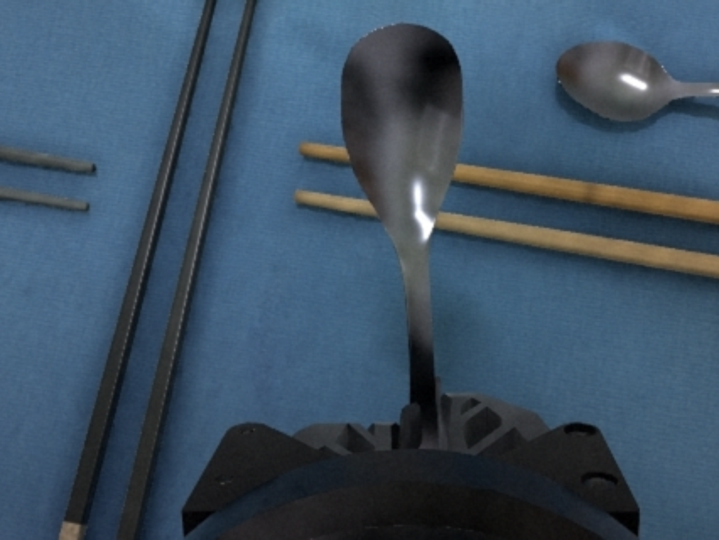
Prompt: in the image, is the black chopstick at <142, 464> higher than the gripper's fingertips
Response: No.

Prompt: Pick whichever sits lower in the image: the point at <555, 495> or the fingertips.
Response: The point at <555, 495>.

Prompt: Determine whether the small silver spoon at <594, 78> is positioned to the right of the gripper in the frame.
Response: Yes.

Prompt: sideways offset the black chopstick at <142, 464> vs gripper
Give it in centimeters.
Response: 8.7 centimeters to the left.

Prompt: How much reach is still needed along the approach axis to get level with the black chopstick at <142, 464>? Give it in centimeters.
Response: 5.1 centimeters.

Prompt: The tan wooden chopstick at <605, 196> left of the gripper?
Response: No.

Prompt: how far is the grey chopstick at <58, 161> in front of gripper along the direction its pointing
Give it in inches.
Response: 3.8 inches.

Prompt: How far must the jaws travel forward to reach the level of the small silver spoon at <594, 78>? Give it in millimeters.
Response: 106 millimeters.

